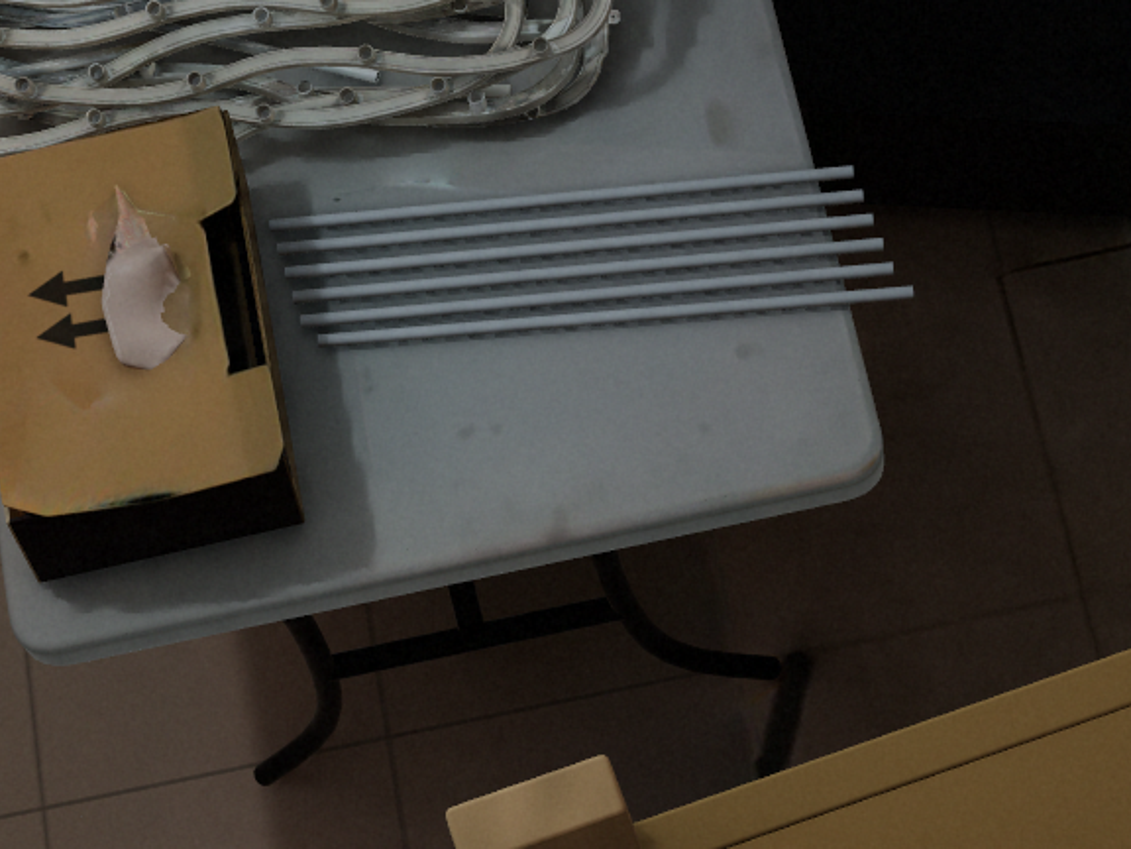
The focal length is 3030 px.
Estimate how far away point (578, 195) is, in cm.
255.8
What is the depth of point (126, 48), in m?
2.617
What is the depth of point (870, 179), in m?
3.246
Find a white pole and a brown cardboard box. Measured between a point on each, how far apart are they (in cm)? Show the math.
White pole: pixel (884, 293), depth ≈ 249.2 cm
Brown cardboard box: pixel (46, 252), depth ≈ 244.3 cm
Gap across the image ≈ 68.3 cm
Depth gap = 249.2 − 244.3 = 4.9 cm
Total distance = √(gap across the image² + depth gap²) = √(68.3² + 4.9²) = 68.5 cm
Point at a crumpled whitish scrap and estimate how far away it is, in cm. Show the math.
Pixel: (144, 274)
Edges: (104, 280), (178, 272)
Size in the image = √((178 − 104)² + (280 − 272)²) = 74 px
Real size ≈ 5.9 cm
Depth = focal length × real size ÷ size in the image = 3030 × 5.9 ÷ 74 = 241.6 cm
